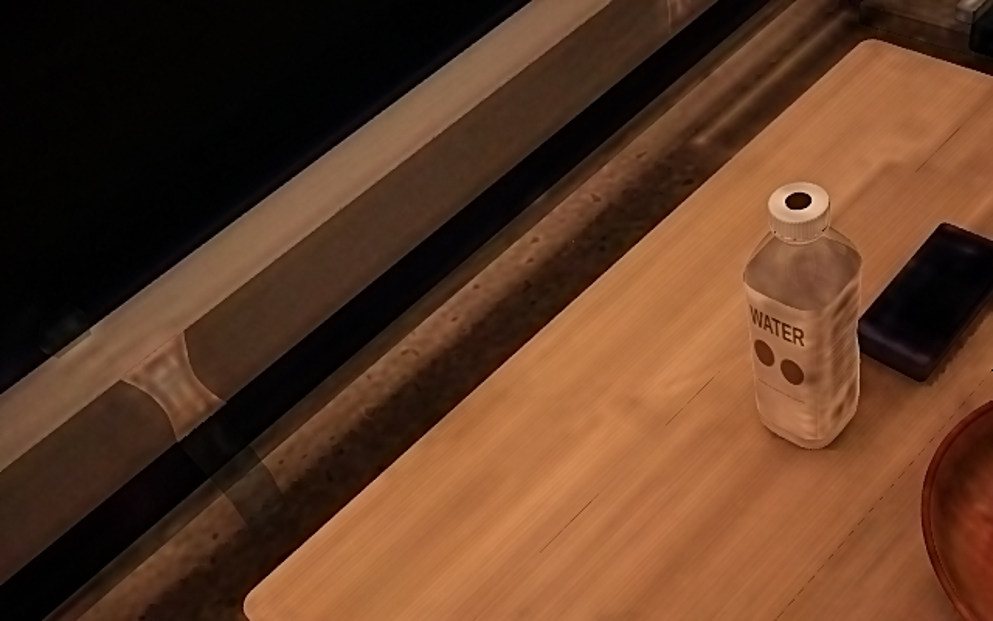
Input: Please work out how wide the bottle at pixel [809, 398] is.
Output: 69 millimeters
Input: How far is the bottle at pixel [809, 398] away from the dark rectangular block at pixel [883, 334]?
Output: 114 millimeters
